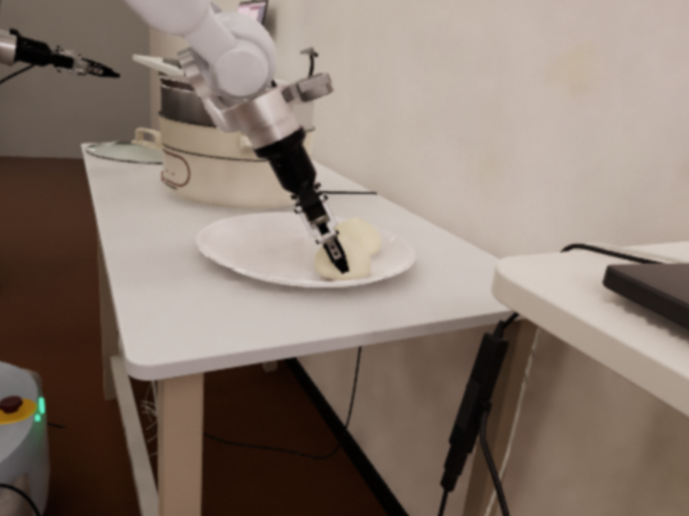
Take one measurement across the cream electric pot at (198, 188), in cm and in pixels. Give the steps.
Real size ≈ 9.3 cm
Edges: (223, 207), (231, 159)
Size in pixels = √((231 - 223)² + (207 - 159)²) = 49 px
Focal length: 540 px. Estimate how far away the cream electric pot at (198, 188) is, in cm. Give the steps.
Distance from the camera = focal length · real size / size in pixels = 540 · 9.3 / 49 = 102.5 cm
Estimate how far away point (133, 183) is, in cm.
110.6
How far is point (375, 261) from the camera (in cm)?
82.0
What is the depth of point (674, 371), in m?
0.309
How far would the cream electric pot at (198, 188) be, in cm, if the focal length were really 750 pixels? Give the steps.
Distance from the camera = focal length · real size / size in pixels = 750 · 9.3 / 49 = 142.3 cm
